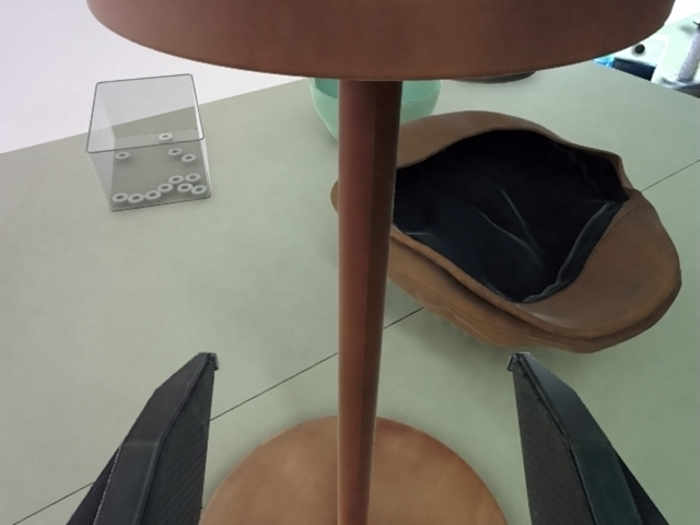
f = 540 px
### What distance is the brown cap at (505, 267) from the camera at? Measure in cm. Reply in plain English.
The brown cap at (505, 267) is at a depth of 39.7 cm.

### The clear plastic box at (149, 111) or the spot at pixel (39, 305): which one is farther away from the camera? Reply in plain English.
Of the clear plastic box at (149, 111) and the spot at pixel (39, 305), the camera is farther from the clear plastic box at (149, 111).

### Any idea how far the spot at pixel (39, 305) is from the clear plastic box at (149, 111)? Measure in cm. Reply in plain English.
Taking depth into account, the spot at pixel (39, 305) and the clear plastic box at (149, 111) are 25.7 cm apart.

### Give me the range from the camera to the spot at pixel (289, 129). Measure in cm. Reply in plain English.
Seen from the camera, the spot at pixel (289, 129) lies at a depth of 58.1 cm.

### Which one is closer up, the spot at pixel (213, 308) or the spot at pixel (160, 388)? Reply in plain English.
Checking the spot at pixel (213, 308) against the spot at pixel (160, 388), the one with less depth is the spot at pixel (160, 388).

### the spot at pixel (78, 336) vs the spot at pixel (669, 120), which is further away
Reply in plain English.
Of the spot at pixel (78, 336) and the spot at pixel (669, 120), the more remote from the camera is the spot at pixel (669, 120).

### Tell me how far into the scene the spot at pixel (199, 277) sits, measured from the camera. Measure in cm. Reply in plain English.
The range from the camera to the spot at pixel (199, 277) is 39.7 cm.

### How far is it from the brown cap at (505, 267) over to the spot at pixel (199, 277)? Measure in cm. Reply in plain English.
The brown cap at (505, 267) and the spot at pixel (199, 277) sit about 22.5 cm from each other.

